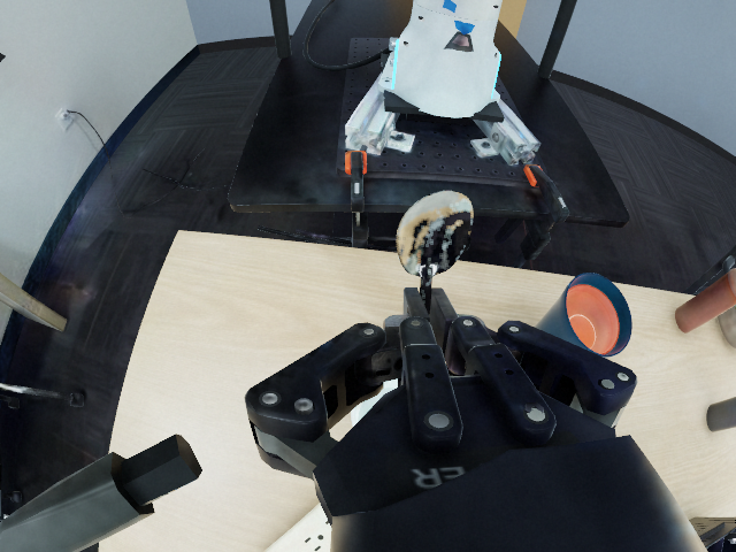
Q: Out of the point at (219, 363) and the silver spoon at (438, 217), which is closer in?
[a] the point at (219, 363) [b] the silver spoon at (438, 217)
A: [b] the silver spoon at (438, 217)
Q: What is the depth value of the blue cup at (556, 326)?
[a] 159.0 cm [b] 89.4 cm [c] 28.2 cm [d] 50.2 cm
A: [c] 28.2 cm
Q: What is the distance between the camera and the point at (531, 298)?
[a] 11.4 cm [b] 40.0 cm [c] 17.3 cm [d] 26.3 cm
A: [b] 40.0 cm
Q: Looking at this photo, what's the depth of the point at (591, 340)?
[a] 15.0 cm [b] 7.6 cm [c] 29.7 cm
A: [c] 29.7 cm
